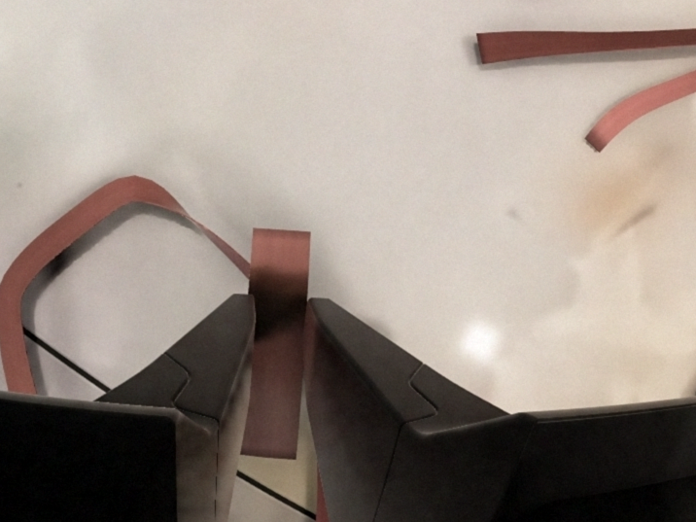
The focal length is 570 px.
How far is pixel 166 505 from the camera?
37 mm

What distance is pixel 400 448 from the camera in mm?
62

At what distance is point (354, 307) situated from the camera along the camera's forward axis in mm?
174

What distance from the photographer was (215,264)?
0.18 metres

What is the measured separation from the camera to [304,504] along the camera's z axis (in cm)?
16.3

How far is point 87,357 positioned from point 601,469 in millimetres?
173

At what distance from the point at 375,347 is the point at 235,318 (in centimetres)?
2.4

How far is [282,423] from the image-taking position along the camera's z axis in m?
0.11

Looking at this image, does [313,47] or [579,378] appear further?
[313,47]

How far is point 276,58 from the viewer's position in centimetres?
19.3

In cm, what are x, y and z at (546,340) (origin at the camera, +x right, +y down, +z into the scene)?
(6.1, 2.4, 16.7)

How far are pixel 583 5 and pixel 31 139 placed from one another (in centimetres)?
22.1

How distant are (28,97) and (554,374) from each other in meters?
0.22

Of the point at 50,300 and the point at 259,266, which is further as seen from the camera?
the point at 50,300

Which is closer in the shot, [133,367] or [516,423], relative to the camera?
[516,423]

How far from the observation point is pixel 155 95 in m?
0.19

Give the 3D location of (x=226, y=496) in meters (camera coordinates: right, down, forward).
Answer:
(-0.017, 0.034, 0.077)

